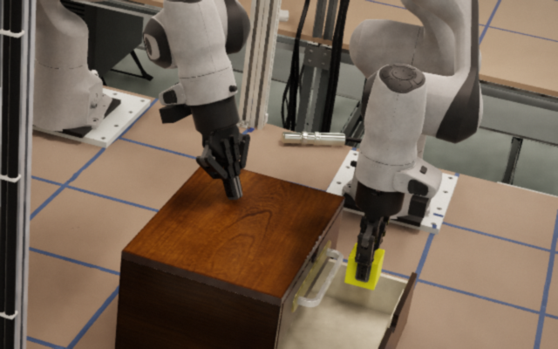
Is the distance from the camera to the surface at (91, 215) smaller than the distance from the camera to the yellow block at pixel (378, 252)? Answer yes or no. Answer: No.
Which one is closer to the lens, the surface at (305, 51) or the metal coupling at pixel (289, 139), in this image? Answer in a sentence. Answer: It's the metal coupling at pixel (289, 139).
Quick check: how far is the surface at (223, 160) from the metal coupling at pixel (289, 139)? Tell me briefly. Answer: 0.70 metres
